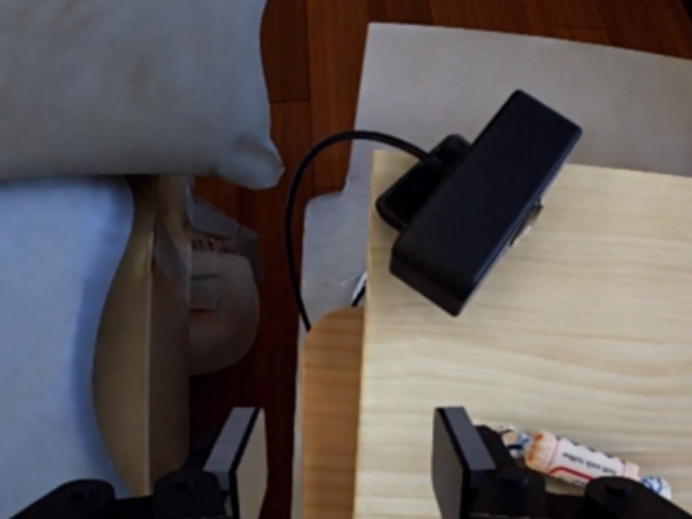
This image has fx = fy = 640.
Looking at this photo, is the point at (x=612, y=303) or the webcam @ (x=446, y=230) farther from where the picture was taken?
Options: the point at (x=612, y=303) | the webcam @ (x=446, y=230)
the point at (x=612, y=303)

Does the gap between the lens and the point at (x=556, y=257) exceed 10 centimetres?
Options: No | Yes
Yes

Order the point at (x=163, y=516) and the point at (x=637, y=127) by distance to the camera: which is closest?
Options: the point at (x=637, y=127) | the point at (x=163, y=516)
the point at (x=163, y=516)

